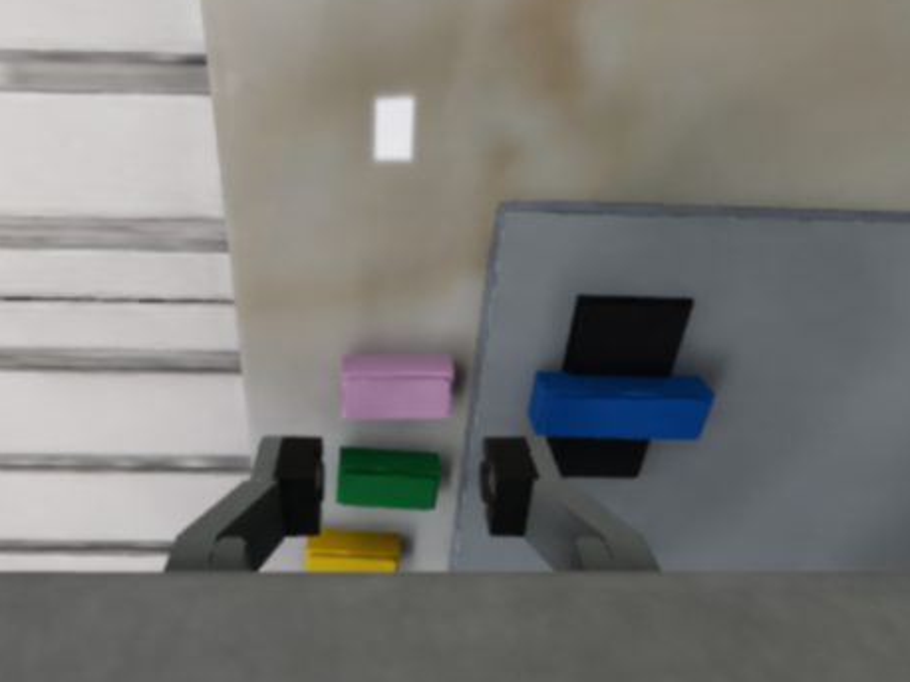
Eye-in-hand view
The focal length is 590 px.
Question: What's the distance from my viewpoint to the black rectangular block near (595, 327) (cm)? Tell me briefly.
Answer: About 16.4 cm from the camera.

Question: Report the depth value at the light pink building block near (422, 376). (Unit: cm) Answer in a sentence.
Answer: Its depth is about 16.7 cm.

Question: Before I do anything, I need to know how wide the light pink building block near (422, 376) is. (Unit: cm) Answer in a sentence.
Answer: It measures about 1.8 cm.

Question: Guess the length of the blue toy block near (597, 402). (Unit: cm) Tell me briefly.
Answer: Estimated 4.9 cm.

Question: Tell me how long the green toy block near (362, 484) is, end to end. (Unit: cm) Tell me briefly.
Answer: Looks like 3.1 cm.

Question: To grasp the green toy block near (362, 484), what opening width is needed (cm)? Tell me briefly.
Answer: Probably around 1.8 cm.

Question: Would the blue toy block near (597, 402) make it through a 3 cm-wide passage? Yes or no?
Answer: Yes.

